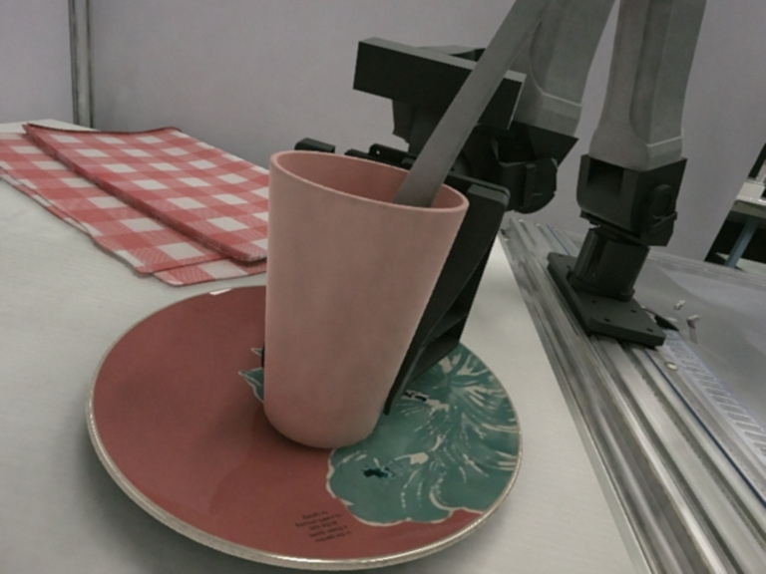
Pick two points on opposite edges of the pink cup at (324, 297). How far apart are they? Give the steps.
True size ≈ 14.2 cm
Edge pixels: (275, 428), (376, 162)
Apparent size = √((376 − 275)² + (428 − 162)²) = 285 px
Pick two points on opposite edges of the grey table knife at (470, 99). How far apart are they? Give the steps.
True size ≈ 1.3 cm
Edge pixels: (457, 92), (484, 108)
Apparent size = √((484 − 457)² + (108 − 92)²) = 31 px
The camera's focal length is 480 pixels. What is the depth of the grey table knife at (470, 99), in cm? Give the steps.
Distance from the camera = focal length × true size ÷ apparent size = 480 × 1.3 ÷ 31 = 20.1 cm
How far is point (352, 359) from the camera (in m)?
0.207
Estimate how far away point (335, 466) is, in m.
0.226
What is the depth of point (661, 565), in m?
0.240
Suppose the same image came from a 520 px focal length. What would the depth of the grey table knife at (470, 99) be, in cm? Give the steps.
Distance from the camera = focal length × true size ÷ apparent size = 520 × 1.3 ÷ 31 = 21.8 cm
